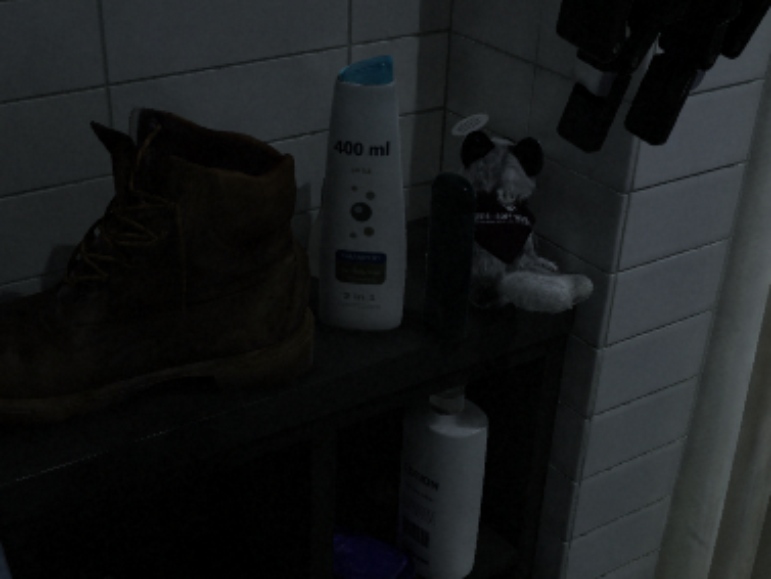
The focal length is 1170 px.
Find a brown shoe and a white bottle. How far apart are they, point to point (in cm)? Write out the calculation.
Brown shoe: at (162, 266), depth ≈ 80.1 cm
White bottle: at (367, 250), depth ≈ 93.7 cm
Gap across the image ≈ 14.3 cm
Depth gap = 93.7 − 80.1 = 13.6 cm
Total distance = √(gap across the image² + depth gap²) = √(14.3² + 13.6²) = 19.7 cm
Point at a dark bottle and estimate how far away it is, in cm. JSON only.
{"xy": [452, 271], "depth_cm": 93.1}
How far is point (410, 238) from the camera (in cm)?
113.5
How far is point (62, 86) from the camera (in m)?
0.900
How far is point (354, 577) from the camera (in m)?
1.112
